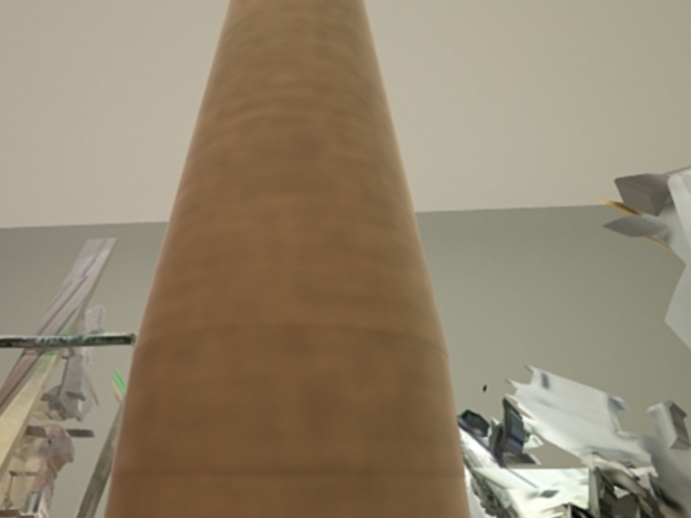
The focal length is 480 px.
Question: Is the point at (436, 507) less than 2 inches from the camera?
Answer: No.

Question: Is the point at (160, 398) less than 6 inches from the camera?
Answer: Yes.

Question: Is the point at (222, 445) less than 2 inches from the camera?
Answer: No.

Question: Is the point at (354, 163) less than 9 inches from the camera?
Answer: Yes.

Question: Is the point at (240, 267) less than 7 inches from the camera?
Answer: Yes.

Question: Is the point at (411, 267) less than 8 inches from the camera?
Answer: Yes.

